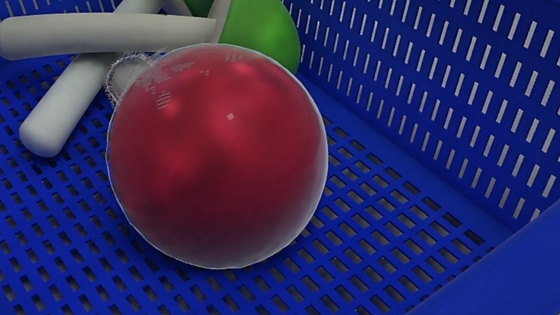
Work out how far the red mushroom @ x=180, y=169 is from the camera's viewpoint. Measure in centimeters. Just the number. 25.3
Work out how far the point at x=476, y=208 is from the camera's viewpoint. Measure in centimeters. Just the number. 31.3
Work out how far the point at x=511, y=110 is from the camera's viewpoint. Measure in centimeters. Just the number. 28.5
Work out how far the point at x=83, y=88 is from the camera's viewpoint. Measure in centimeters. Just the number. 35.0
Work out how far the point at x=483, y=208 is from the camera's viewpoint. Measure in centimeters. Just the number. 31.0
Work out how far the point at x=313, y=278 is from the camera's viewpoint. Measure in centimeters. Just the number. 28.9
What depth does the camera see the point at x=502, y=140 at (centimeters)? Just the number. 29.3
